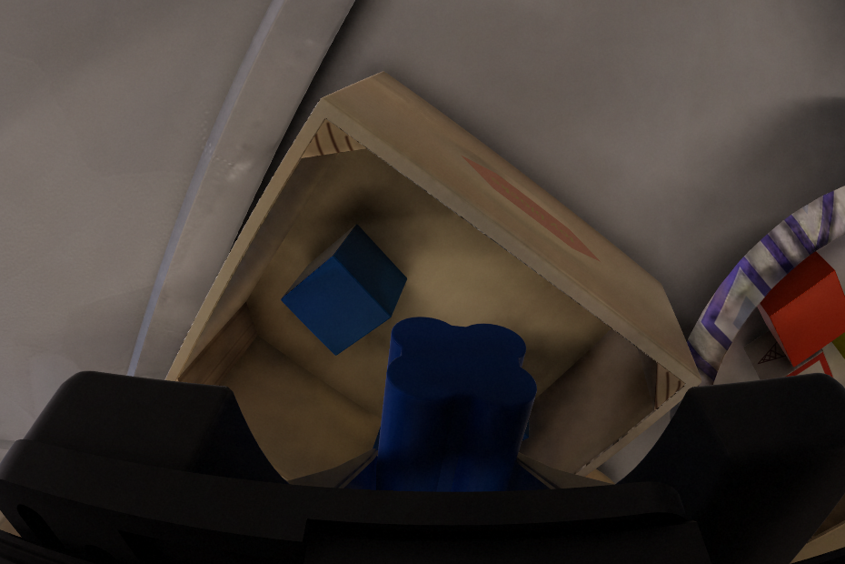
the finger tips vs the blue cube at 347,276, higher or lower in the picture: Lower
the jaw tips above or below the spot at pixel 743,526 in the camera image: Above
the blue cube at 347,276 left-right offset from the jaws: Left 3.1 centimeters
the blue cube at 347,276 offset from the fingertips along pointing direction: 4.9 centimeters
